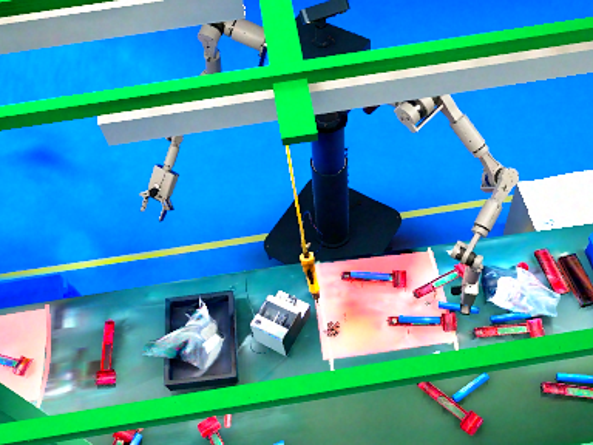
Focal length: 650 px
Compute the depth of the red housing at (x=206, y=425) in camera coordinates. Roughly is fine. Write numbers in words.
seven feet

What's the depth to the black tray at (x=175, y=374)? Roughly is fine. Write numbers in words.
seven feet

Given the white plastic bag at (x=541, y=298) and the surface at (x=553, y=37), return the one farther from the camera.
the white plastic bag at (x=541, y=298)

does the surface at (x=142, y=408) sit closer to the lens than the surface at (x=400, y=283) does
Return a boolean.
true

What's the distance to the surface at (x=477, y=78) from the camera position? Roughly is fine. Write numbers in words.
four feet

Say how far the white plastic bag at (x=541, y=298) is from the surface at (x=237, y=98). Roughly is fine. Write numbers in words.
five feet

